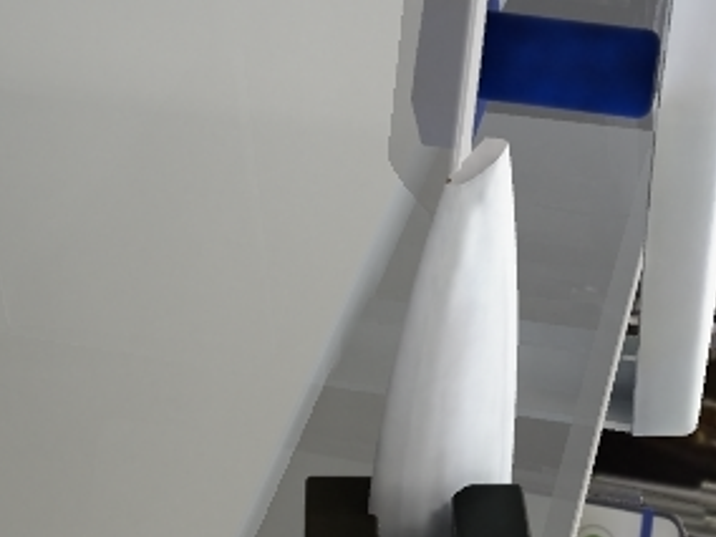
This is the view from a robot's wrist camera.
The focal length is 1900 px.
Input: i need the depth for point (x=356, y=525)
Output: 17.9cm
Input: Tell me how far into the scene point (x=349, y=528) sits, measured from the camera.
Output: 17.8cm
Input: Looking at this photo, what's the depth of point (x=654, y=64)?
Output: 46.4cm
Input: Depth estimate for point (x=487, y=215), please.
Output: 17.1cm
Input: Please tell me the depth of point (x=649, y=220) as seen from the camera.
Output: 37.9cm
